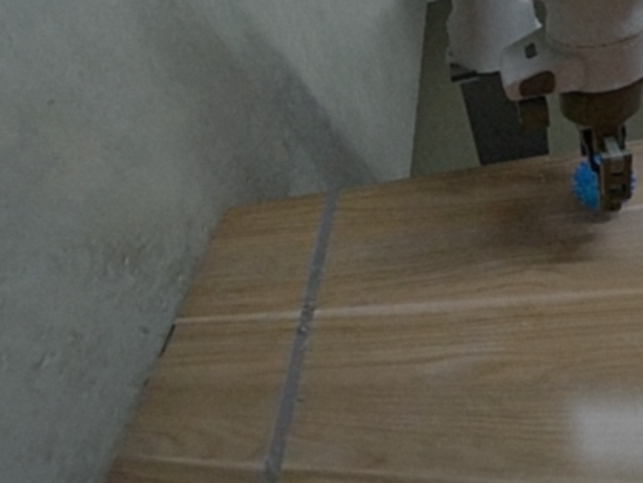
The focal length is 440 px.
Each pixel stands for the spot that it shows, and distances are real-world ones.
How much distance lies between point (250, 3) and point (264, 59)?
0.123 meters

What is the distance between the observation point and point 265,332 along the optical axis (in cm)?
61.2

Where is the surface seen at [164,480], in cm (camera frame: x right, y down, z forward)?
(-16.9, 26.2, 55.4)

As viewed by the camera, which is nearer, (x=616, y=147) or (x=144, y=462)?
(x=616, y=147)

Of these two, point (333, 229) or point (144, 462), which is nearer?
point (144, 462)

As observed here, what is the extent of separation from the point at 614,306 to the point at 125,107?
67.9 cm

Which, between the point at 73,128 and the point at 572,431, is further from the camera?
the point at 73,128

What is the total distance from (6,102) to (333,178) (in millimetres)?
803

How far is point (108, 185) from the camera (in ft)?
2.060

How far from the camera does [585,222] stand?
1.608 ft

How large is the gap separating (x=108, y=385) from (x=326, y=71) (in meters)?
0.981

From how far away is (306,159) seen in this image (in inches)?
43.37

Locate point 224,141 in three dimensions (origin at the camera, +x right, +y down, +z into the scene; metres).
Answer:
(-0.175, -0.195, 0.839)

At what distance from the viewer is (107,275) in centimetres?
61.8

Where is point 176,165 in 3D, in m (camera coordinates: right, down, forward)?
(-0.226, -0.128, 0.733)

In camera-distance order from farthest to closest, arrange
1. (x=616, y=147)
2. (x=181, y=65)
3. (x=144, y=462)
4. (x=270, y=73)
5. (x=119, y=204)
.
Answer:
(x=270, y=73), (x=181, y=65), (x=119, y=204), (x=144, y=462), (x=616, y=147)

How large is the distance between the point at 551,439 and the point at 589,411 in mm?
43

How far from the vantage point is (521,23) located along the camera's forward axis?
67.0cm

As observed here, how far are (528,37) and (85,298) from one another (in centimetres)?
58.6

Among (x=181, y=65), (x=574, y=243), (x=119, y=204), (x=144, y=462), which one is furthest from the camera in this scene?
(x=181, y=65)

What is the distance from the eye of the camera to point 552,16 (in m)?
0.327

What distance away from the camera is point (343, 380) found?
1.711 ft

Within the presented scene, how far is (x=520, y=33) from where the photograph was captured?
67.8cm
